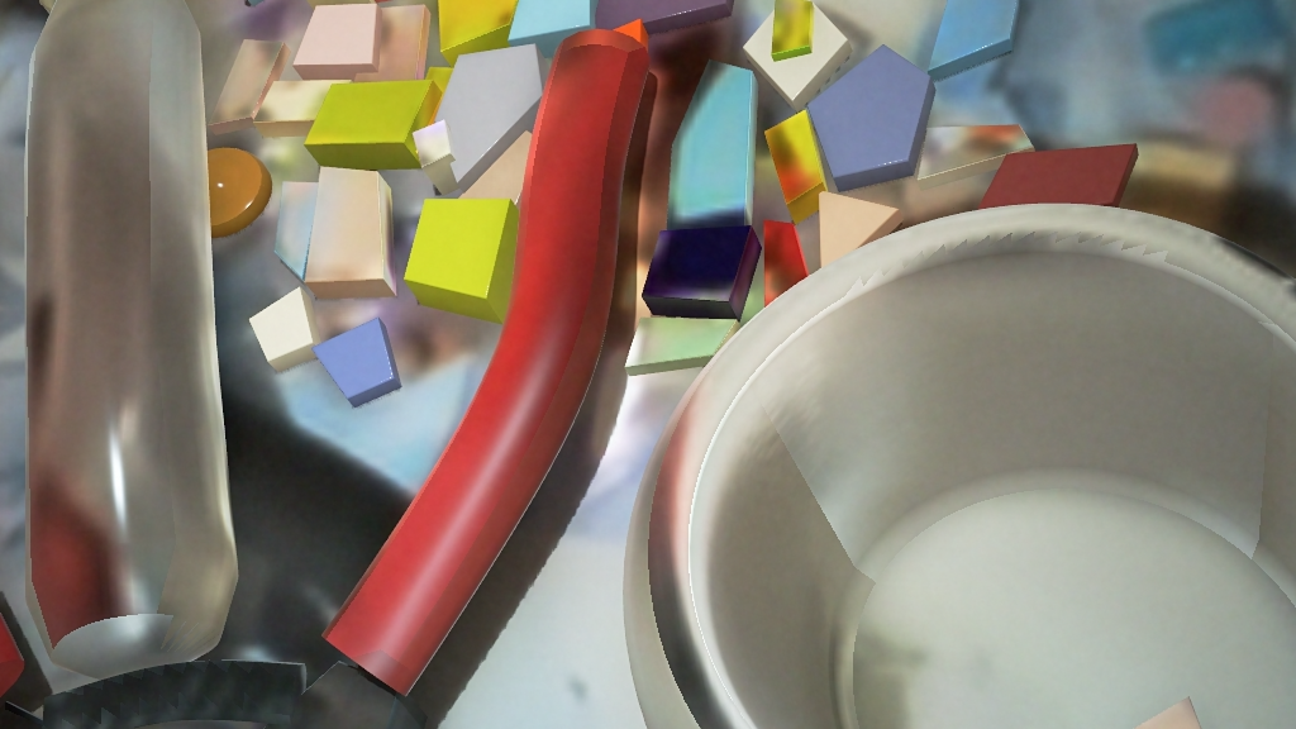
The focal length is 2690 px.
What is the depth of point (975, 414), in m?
0.36
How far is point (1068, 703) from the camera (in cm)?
36.3
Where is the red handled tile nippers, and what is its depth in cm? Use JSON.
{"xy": [417, 610], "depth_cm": 38.5}
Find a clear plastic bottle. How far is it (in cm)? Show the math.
Position in the image: (134, 81)
Endpoints: (25, 340), (216, 339)
Size in the image = sqrt((216 - 25)**2 + (340 - 339)**2) = 191 px
Actual size ~ 2.9 cm
Distance = focal length * actual size / size in the image = 2690 * 2.9 / 191 = 40.8 cm
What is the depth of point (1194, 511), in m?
0.37
